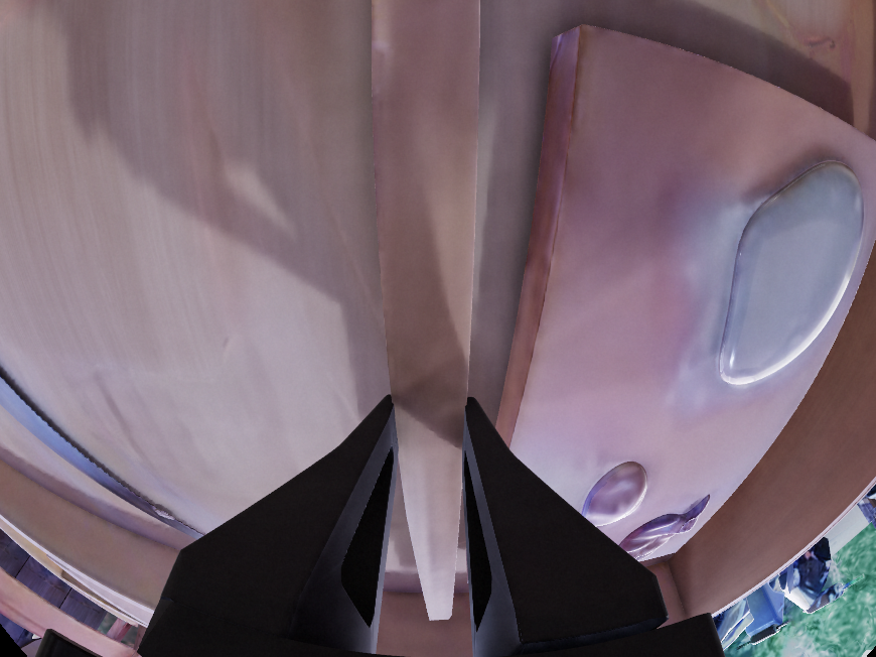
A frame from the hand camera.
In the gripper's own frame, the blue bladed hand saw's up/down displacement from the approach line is 9.9cm down.
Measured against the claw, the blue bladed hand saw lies left.
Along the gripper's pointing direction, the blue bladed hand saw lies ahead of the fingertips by 1.7cm.
